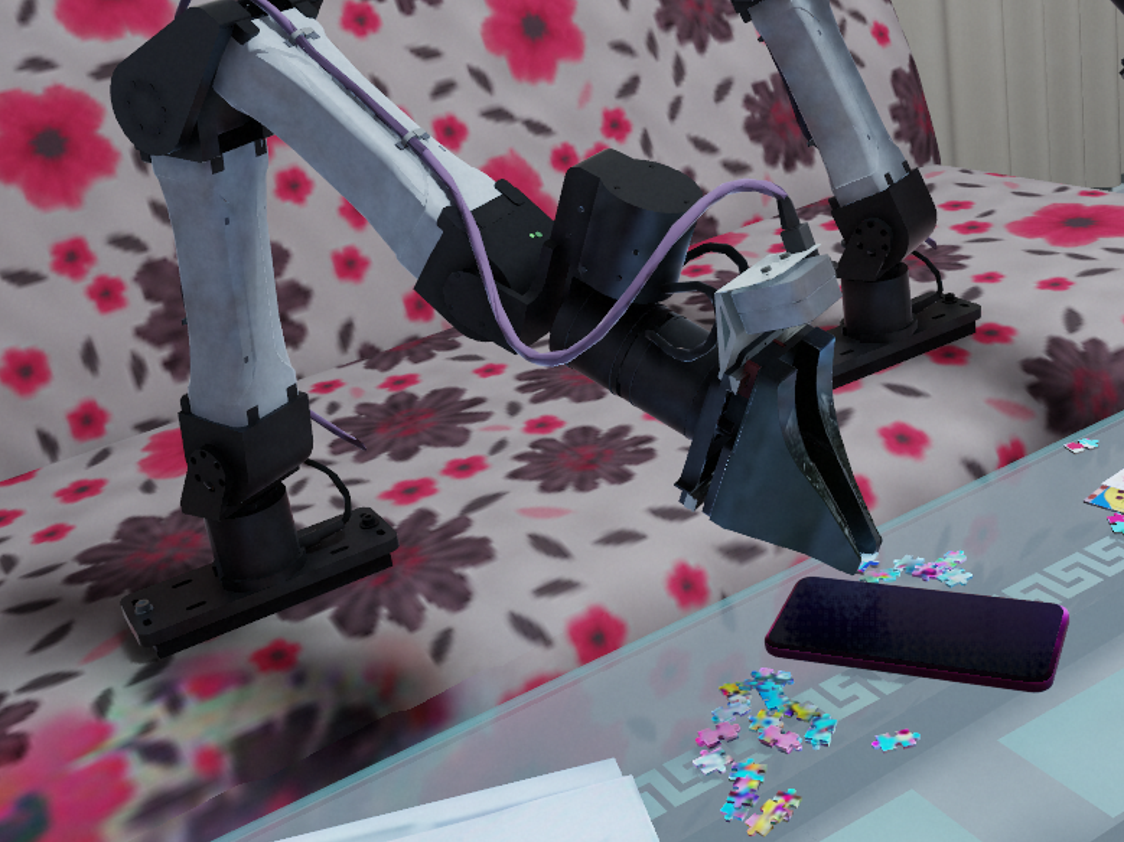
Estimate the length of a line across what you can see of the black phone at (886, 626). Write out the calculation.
True span ≈ 17.0 cm
Opposite edges: (779, 612), (1061, 650)
Span in pixels = √((1061 - 779)² + (650 - 612)²) = 285 px
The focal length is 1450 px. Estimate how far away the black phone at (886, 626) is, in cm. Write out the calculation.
Depth = focal length × true span / span in pixels = 1450 × 17.0 / 285 = 86.5 cm
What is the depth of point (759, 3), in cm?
126.3
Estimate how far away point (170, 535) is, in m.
1.207
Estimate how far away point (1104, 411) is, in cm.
130.7
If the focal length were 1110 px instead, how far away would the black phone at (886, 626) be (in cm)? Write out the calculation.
Depth = focal length × true span / span in pixels = 1110 × 17.0 / 285 = 66.2 cm
